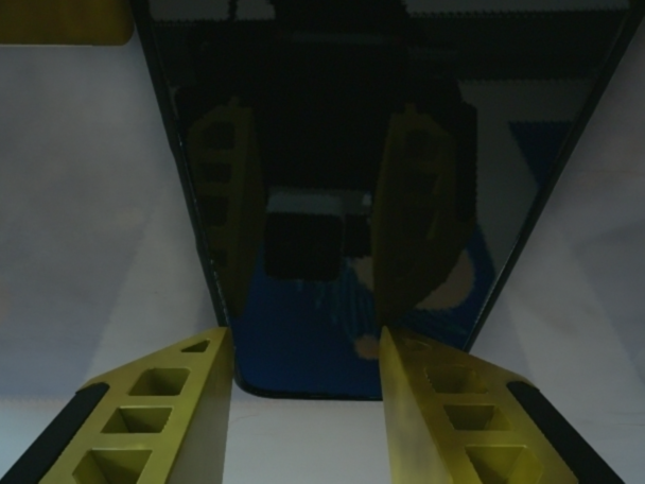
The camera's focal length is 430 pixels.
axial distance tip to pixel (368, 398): 0.8 cm
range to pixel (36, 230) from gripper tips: 7.7 cm
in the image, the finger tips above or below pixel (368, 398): Above
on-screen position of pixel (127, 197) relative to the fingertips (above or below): Above
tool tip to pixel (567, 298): 7.6 cm
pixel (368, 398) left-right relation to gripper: Right
